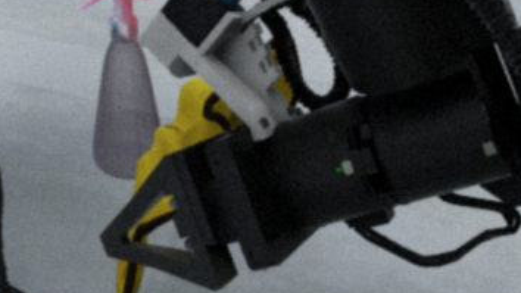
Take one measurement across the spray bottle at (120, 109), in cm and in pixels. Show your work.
True span ≈ 7.1 cm
Edge pixels: (97, 106), (158, 114)
Span in the image = √((158 − 97)² + (114 − 106)²) = 62 px
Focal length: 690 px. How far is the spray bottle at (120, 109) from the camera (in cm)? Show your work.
Distance from the camera = focal length × true span / span in the image = 690 × 7.1 / 62 = 79.0 cm
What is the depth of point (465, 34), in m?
0.27
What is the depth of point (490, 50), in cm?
28.6
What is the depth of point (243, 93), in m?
0.34
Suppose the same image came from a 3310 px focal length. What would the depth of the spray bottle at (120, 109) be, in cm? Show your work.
Distance from the camera = focal length × true span / span in the image = 3310 × 7.1 / 62 = 379.0 cm
